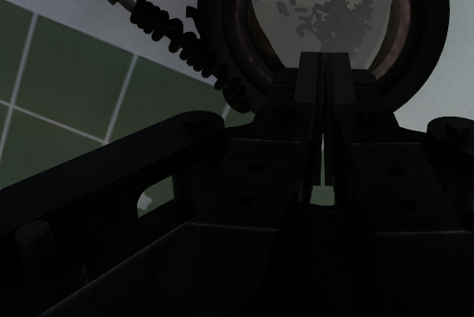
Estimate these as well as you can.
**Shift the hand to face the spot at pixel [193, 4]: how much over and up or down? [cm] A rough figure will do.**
Move 6 cm to the left and 0 cm up.

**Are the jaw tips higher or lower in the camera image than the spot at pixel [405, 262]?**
In the camera image, the jaw tips appear higher than the spot at pixel [405, 262].

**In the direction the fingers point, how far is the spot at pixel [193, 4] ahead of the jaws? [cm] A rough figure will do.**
9 cm in the pointing direction.

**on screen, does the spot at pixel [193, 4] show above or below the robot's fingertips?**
The spot at pixel [193, 4] appears above the robot's fingertips in the picture.

